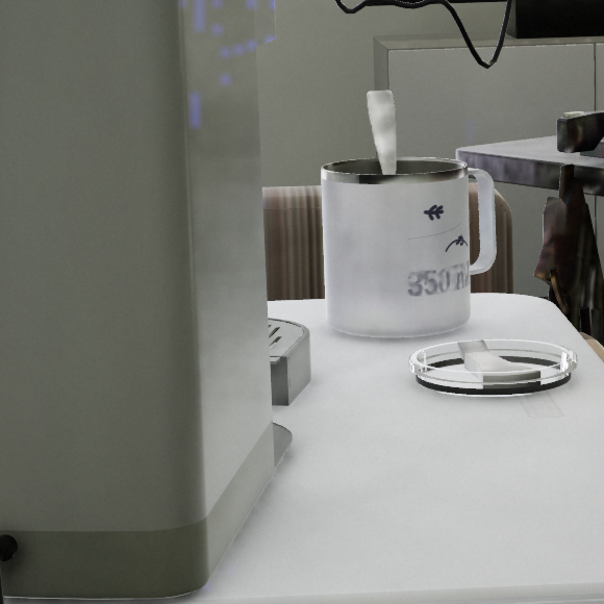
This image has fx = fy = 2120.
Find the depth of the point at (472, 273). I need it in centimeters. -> about 132cm
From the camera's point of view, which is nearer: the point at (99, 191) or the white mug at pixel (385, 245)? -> the point at (99, 191)
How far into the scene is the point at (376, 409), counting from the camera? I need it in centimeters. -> about 109cm
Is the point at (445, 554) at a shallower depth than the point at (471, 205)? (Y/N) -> Y
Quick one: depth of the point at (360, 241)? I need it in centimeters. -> about 125cm
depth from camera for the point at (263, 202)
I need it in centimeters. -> about 212cm
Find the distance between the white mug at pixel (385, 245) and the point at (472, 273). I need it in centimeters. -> about 9cm
